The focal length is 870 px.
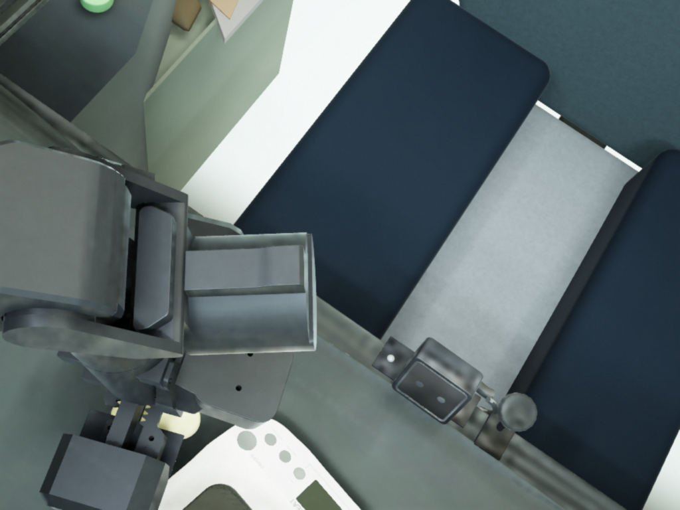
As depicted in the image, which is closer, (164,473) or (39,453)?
(164,473)

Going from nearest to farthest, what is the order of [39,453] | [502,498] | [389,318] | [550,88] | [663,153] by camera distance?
[39,453] < [502,498] < [389,318] < [663,153] < [550,88]

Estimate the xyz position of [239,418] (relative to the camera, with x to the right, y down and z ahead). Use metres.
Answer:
(-0.054, 0.088, 0.469)

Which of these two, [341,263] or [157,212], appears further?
[341,263]

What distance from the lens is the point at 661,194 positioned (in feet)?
2.936

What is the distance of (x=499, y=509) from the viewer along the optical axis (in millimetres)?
620

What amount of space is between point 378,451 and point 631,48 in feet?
1.786

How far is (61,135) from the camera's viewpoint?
66.2 cm

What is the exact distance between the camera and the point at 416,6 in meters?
0.927

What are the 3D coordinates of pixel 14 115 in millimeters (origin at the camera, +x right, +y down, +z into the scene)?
(-248, -106, 661)

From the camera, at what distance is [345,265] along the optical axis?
2.646 ft

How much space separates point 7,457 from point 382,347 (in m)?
0.270

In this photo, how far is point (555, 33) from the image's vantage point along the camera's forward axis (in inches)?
37.65

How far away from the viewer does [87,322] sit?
0.338 m

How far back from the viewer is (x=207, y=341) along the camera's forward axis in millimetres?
399

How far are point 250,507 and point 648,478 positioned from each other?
0.409 meters

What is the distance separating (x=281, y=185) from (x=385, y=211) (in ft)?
0.337

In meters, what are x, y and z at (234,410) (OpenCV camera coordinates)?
(-0.056, 0.083, 0.462)

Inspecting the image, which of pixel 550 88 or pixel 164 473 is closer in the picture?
pixel 164 473

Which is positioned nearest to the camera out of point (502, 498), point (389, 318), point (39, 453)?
point (39, 453)

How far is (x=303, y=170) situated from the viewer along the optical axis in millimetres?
833

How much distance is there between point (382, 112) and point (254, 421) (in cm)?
47.7

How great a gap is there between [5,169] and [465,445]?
0.413 metres
